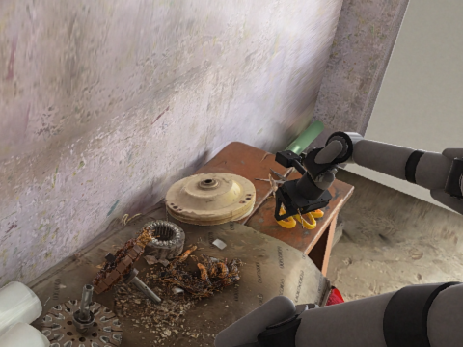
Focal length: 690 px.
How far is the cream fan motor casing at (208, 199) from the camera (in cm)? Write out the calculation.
Actual span ~ 20.0 cm
Edges: (165, 199), (255, 199)
Span in pixels = 255 - 165 = 90 px
Depth = focal length * actual span / span in pixels = 690 * 20.0 / 90 = 153.3 cm
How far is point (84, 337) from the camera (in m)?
1.14
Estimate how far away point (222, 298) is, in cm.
131.6
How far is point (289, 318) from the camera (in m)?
0.82
